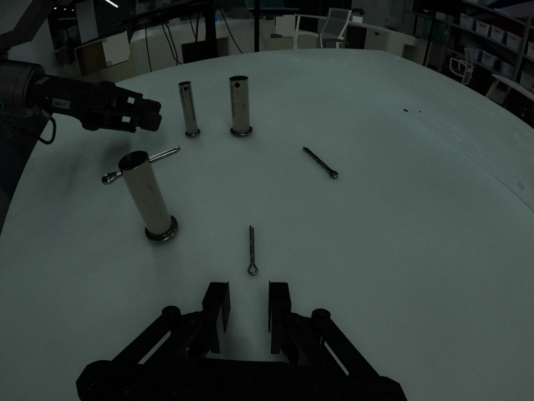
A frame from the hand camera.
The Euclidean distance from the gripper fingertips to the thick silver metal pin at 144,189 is 8 cm.
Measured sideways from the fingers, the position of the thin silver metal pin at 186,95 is 8 cm left.
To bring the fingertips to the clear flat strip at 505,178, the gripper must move 33 cm right, 4 cm up and 12 cm forward.
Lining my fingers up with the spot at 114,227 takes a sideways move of 11 cm left.
